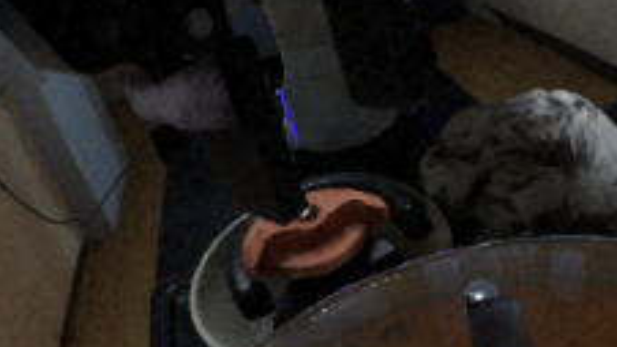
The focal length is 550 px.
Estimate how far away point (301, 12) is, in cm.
64.3
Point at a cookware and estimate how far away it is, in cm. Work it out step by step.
Location: (315, 244)
Edges: (226, 282), (412, 194)
Span in the image = √((412 − 226)² + (282 − 194)²) = 206 px
Real span ≈ 8.4 cm
Depth = focal length × real span ÷ span in the image = 550 × 8.4 ÷ 206 = 22.4 cm
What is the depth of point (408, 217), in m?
0.218
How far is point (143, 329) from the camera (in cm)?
172.0
